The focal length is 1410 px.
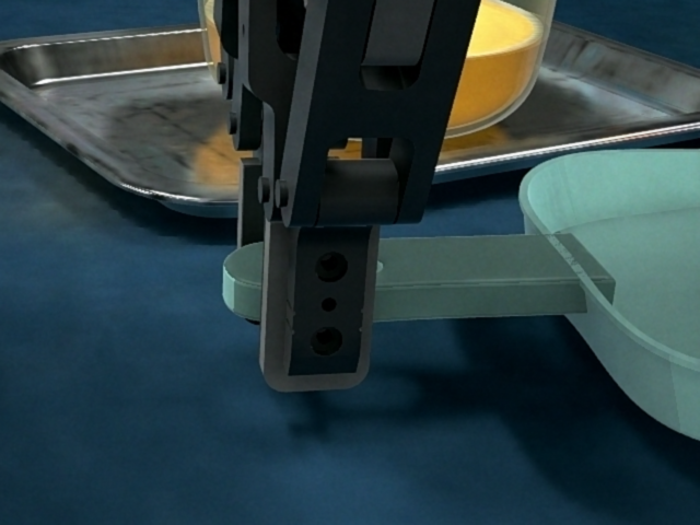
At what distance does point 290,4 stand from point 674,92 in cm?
31.1

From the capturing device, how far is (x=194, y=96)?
1.676 ft

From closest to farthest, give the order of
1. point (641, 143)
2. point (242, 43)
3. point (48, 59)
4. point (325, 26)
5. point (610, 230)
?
point (325, 26), point (242, 43), point (610, 230), point (641, 143), point (48, 59)

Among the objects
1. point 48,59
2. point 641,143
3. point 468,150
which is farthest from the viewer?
point 48,59

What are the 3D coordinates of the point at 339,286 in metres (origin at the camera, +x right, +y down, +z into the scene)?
(-0.002, 0.005, 0.273)

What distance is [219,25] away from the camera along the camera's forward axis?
290 mm

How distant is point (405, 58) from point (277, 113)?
4.2 cm

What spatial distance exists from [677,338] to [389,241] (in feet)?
0.220

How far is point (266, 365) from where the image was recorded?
28.5cm

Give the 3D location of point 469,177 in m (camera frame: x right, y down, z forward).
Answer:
(0.038, -0.027, 0.448)

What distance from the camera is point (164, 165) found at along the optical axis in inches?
17.30

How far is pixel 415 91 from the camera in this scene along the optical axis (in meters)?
0.228

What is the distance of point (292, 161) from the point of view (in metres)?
0.242

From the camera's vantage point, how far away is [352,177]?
0.809ft

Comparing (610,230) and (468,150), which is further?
(468,150)

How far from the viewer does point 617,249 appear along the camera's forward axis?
0.357 m

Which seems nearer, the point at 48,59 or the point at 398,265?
the point at 398,265

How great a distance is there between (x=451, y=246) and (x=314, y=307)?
0.050 m

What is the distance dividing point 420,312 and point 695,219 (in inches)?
4.48

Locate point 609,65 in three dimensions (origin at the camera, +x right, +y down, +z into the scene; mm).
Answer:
(103, -79, 560)

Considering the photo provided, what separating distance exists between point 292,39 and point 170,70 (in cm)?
28.6

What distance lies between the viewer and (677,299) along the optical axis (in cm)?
33.0
